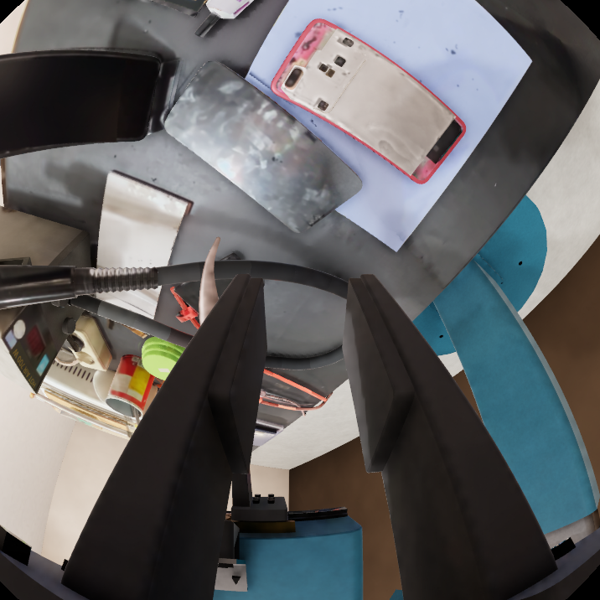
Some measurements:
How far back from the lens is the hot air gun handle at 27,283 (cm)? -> Approx. 12.8 cm.
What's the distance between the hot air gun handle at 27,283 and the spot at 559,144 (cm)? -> Approx. 49.9 cm.
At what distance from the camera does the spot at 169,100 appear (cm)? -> Approx. 16.3 cm.
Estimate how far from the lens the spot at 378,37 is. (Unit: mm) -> Approx. 135 mm.
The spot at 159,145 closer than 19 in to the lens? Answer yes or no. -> Yes.
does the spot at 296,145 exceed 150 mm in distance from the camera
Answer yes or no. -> Yes.
